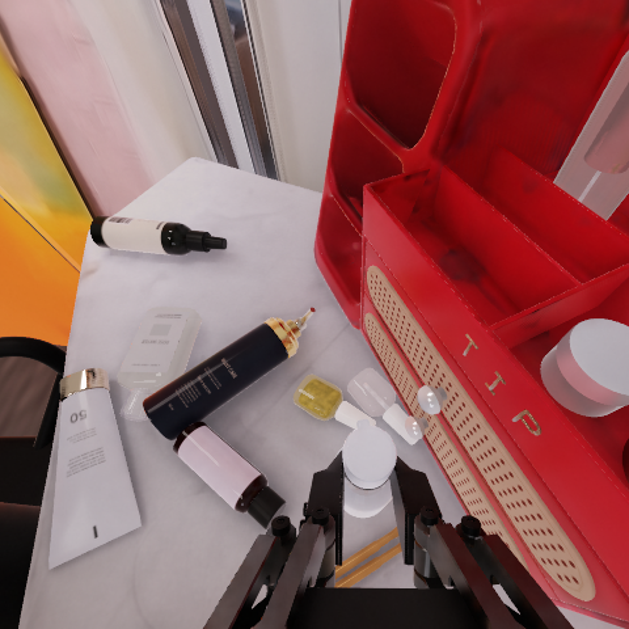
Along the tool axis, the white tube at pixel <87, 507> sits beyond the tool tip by 6.3 cm.
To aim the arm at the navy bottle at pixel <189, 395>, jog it 13.9 cm left and 0.3 cm up.
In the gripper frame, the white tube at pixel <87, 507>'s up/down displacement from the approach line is 7.6 cm down.
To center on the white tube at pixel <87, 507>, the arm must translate left.
